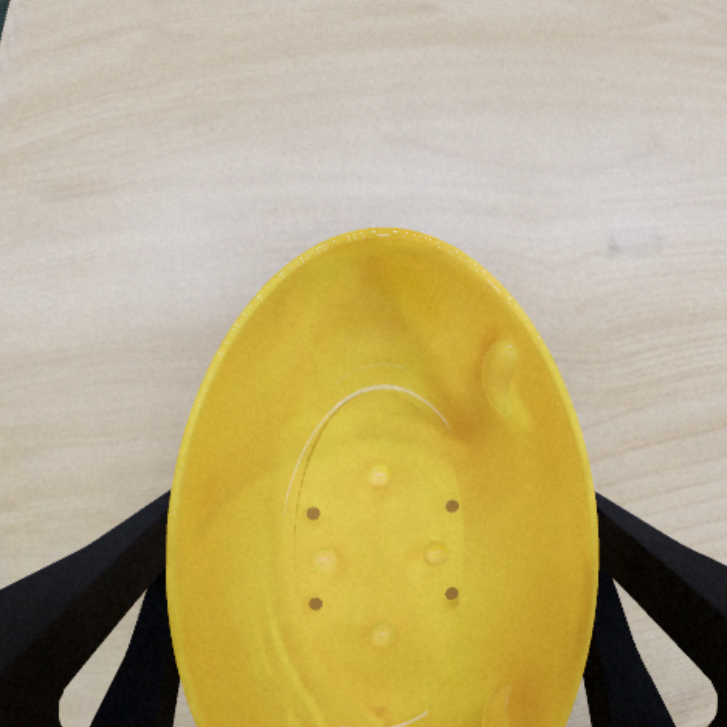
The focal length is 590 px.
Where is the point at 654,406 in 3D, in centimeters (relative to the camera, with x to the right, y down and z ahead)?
(9.3, 1.3, 17.5)

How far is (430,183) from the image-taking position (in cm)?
18.3

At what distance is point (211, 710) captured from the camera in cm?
9.7

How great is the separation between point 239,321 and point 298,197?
9.4cm

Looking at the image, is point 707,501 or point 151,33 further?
point 151,33

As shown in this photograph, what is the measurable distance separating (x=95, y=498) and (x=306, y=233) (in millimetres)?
107

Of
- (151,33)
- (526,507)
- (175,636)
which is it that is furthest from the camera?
(151,33)

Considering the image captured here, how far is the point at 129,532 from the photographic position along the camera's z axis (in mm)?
87

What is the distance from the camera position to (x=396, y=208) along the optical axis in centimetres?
18.2

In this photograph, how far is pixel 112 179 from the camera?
0.605ft

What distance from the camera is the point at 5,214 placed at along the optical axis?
0.183 m

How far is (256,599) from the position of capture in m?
0.122

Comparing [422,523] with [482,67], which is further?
[482,67]

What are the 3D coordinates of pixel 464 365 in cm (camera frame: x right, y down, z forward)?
(2.1, 0.0, 12.5)

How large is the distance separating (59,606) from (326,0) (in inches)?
8.32

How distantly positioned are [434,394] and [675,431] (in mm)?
96

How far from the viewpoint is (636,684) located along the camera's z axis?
8.8cm

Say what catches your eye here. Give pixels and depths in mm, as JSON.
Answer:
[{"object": "yellow soap dish", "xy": [365, 594], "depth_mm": 128}]
